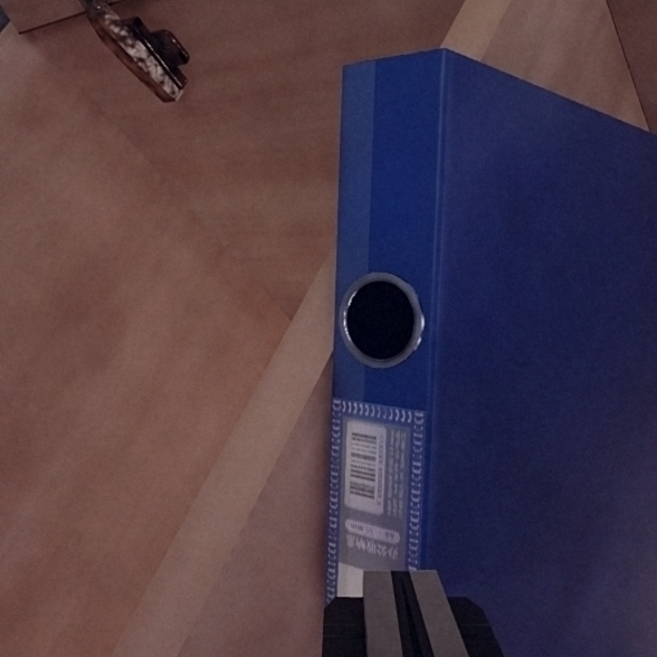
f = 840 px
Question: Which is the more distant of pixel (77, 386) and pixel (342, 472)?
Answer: Pixel (77, 386).

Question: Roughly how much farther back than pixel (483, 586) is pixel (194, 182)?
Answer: Approx. 45.3 centimetres.

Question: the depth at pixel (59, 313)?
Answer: Approx. 67.6 centimetres.

